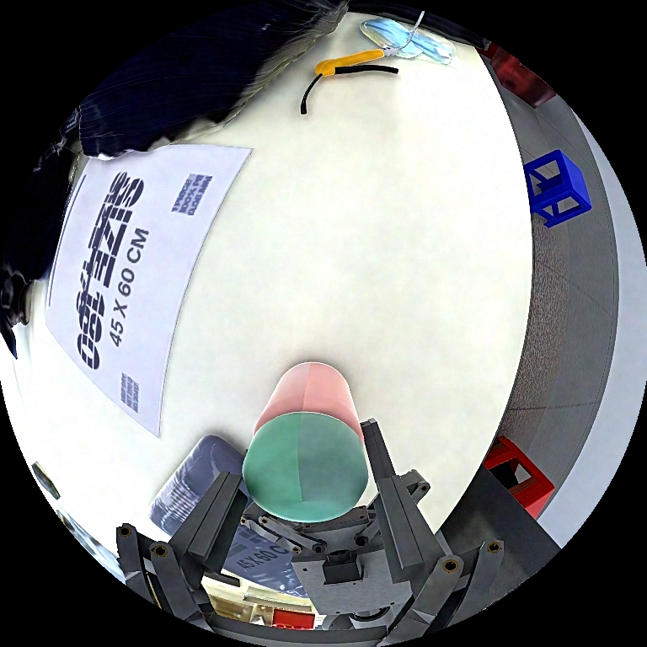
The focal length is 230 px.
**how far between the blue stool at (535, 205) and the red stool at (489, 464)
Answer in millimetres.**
1615 mm.

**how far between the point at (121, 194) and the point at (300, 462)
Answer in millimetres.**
434 mm.

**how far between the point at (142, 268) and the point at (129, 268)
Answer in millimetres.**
31 mm.

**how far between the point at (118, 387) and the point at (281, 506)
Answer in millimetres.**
336 mm.

